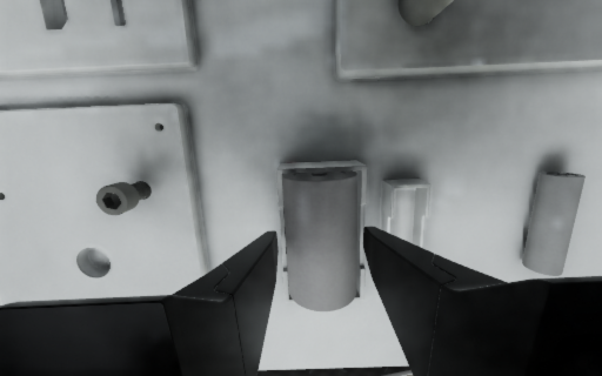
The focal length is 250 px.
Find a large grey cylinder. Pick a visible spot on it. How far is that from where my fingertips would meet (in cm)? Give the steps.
Where the fingertips would meet: pixel (320, 240), depth ≈ 10.9 cm
Large grey cylinder: pixel (319, 257), depth ≈ 10.0 cm
Ahead = object depth - fingertip depth = 10.0 - 10.9 = -0.9 cm
Right of the fingertips ≈ -0.1 cm
Down from the fingertips ≈ 0.5 cm
Total distance = sqrt(ahead^2 + right^2 + down^2) = sqrt((-0.9)^2 + (-0.1)^2 + 0.5^2) = 1.0 cm
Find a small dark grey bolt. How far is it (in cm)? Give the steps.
Position in the image: (127, 199)
Opposite edges: (117, 183), (130, 209)
Apparent size = sqrt((130 - 117)^2 + (209 - 183)^2) = 29 px
Physical size ≈ 1.2 cm
Distance = focal length * physical size / apparent size = 250 * 1.2 / 29 = 10.3 cm
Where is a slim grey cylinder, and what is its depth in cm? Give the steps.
Position in the image: (563, 189)
Opposite edges: (542, 273), (562, 173)
Apparent size = sqrt((562 - 542)^2 + (273 - 173)^2) = 102 px
Physical size ≈ 5.0 cm
Distance = focal length * physical size / apparent size = 250 * 5.0 / 102 = 12.3 cm
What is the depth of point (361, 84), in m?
0.117
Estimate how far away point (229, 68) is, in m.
0.116
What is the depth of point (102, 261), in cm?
13.6
